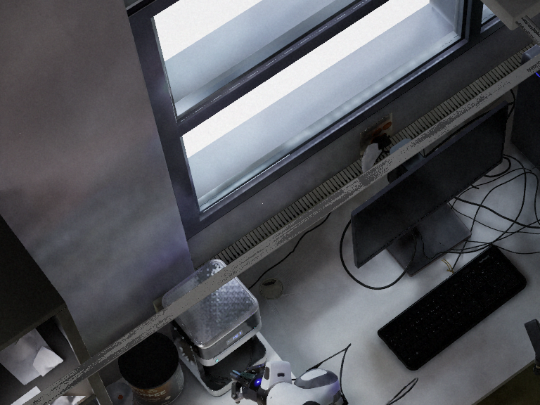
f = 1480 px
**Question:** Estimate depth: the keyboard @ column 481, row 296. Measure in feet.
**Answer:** 14.4 feet

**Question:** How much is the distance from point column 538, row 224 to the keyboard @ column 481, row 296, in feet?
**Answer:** 1.0 feet

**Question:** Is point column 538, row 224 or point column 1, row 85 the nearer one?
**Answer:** point column 1, row 85

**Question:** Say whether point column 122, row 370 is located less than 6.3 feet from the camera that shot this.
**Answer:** no

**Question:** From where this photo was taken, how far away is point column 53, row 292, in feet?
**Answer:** 10.1 feet

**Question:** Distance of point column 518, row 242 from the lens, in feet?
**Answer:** 14.7 feet

